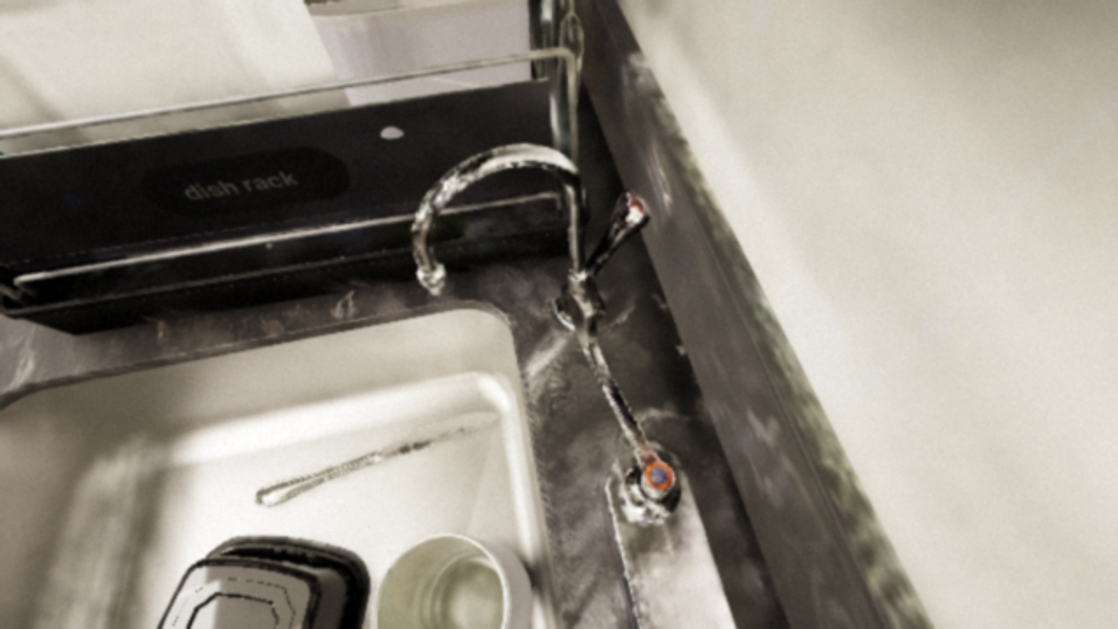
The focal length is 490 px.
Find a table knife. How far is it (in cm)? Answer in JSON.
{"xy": [278, 491], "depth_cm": 44.2}
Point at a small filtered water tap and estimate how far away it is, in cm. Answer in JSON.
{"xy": [430, 268], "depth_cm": 25.4}
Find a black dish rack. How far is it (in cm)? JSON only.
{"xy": [276, 191], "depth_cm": 29.4}
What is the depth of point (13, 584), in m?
0.368
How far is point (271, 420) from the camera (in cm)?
47.7
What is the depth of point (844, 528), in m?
0.193
